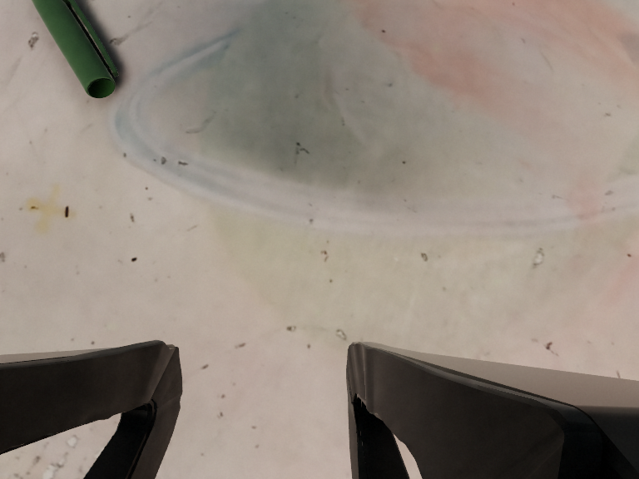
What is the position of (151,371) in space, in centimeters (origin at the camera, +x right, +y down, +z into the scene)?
(-3.1, 2.4, 7.2)

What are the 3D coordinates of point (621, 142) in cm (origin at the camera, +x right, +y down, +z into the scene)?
(13.0, -4.2, 16.8)

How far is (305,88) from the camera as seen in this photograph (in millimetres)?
179

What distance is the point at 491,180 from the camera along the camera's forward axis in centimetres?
16.9

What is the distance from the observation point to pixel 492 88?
174 millimetres

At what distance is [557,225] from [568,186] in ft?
0.059

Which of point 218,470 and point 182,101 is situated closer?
point 218,470

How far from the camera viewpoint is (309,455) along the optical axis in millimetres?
158

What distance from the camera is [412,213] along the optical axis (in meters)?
0.169

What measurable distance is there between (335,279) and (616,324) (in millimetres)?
115

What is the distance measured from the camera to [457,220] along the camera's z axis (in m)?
0.167

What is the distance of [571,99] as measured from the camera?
6.76 inches

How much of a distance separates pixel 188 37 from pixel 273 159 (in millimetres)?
73

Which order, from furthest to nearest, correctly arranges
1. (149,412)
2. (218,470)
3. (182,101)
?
(182,101), (218,470), (149,412)

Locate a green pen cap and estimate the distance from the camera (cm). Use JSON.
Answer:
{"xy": [93, 69], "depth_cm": 17.1}

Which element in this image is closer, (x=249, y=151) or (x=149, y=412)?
(x=149, y=412)

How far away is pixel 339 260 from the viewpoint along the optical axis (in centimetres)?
16.8

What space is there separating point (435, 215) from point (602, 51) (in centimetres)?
10.7
